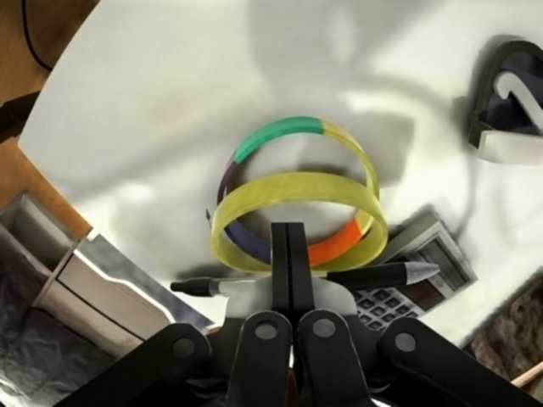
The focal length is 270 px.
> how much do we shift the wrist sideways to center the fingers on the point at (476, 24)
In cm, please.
About 7.4 centimetres to the right.
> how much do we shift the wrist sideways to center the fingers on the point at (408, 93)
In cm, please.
About 4.6 centimetres to the right.
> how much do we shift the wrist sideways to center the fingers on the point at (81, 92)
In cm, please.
About 8.7 centimetres to the left.
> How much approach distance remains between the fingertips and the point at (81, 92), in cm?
2.5 centimetres or so.
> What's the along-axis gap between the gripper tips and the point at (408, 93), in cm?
About 2.1 centimetres along the axis.
